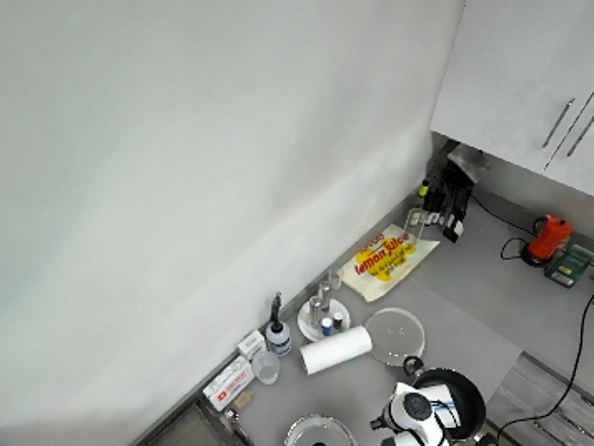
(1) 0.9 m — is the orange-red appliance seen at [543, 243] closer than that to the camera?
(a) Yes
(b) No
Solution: (b) No
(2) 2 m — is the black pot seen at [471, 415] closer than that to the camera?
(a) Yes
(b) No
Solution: (a) Yes
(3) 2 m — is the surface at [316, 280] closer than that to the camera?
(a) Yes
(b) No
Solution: (a) Yes
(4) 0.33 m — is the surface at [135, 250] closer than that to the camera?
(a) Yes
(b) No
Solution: (b) No
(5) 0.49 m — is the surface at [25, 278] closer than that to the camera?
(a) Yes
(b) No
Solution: (b) No
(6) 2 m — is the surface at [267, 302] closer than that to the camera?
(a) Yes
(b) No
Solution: (a) Yes
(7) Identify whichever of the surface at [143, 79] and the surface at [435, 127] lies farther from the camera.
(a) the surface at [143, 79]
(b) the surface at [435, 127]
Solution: (b) the surface at [435, 127]
